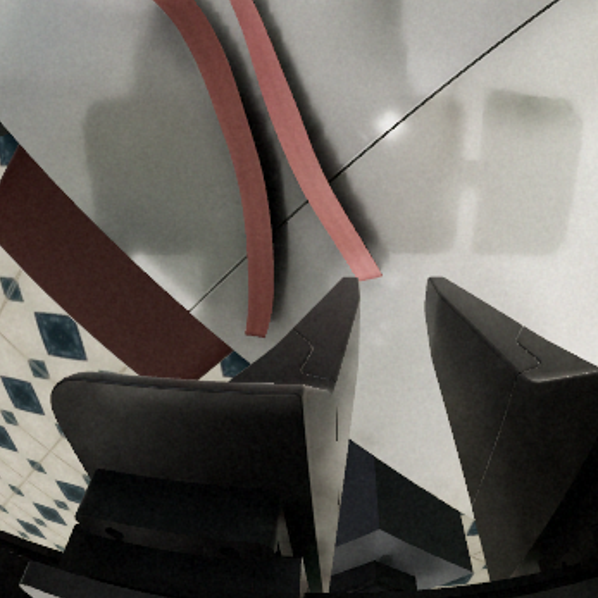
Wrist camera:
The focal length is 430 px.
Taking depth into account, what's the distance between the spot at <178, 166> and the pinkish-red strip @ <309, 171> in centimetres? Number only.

5.4

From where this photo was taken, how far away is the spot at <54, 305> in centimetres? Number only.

81.9

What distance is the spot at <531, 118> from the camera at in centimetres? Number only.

14.0

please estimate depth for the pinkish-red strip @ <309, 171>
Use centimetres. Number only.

15.4

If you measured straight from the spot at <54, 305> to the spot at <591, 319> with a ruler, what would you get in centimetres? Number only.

91.9

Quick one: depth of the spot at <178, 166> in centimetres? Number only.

16.4

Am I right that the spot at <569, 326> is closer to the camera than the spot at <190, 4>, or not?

No.

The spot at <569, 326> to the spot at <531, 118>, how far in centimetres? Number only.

10.6

